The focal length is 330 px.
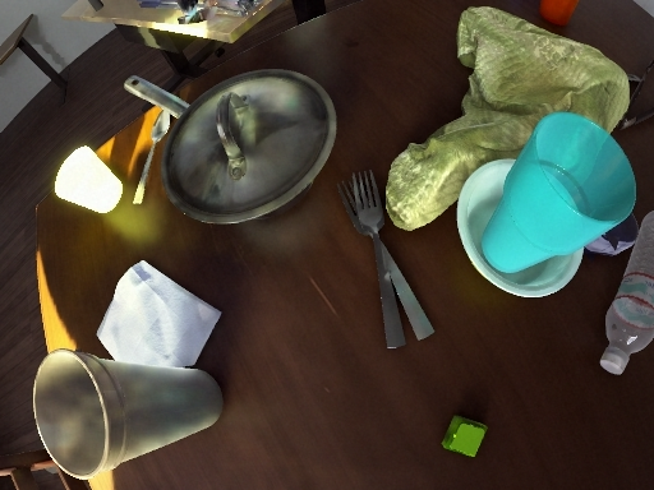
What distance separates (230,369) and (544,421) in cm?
33.5

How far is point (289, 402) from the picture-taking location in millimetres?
305

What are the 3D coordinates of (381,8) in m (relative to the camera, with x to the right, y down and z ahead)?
(0.096, -0.420, 0.478)

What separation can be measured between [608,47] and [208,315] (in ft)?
2.653

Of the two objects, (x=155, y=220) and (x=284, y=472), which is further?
(x=155, y=220)

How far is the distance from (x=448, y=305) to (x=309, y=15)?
2.508ft

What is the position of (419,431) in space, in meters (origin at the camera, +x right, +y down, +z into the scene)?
(0.089, 0.180, 0.275)

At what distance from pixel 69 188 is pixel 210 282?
0.921 feet

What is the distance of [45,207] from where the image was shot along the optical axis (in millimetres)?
470

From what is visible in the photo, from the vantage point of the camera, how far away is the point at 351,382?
0.992ft

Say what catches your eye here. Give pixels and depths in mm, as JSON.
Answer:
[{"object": "pot lid", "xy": [228, 165], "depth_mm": 298}, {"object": "metal cutlery", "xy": [392, 327], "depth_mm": 308}, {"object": "white napkin", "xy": [146, 311], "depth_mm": 354}, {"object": "tall gray cup", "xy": [144, 400], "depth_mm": 192}, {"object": "teal cup", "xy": [539, 209], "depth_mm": 179}]

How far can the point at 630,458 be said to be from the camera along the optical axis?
0.207 metres

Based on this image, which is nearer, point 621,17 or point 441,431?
point 441,431

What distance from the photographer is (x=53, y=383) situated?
0.175 meters

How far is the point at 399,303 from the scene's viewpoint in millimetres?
320

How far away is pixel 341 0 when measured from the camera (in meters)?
1.656

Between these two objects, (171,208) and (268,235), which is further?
(171,208)

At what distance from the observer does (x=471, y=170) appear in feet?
0.957
